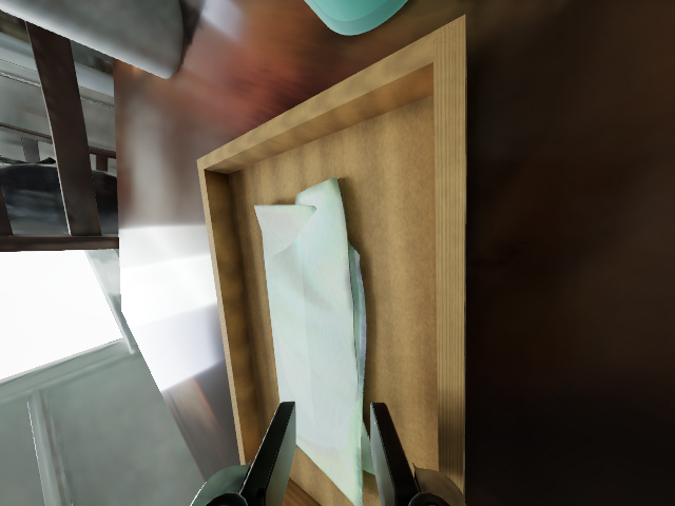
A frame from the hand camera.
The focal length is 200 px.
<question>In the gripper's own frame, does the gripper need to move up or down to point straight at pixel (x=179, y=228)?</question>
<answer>Up</answer>
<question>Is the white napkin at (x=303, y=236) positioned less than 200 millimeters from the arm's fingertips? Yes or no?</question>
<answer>Yes</answer>
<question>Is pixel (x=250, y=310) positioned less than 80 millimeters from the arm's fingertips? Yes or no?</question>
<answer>No</answer>
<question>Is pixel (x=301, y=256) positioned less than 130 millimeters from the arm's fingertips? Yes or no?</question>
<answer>Yes</answer>
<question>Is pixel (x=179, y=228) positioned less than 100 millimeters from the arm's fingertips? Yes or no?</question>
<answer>No</answer>
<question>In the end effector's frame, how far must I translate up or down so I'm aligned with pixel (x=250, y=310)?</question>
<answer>Up: 34 millimeters</answer>
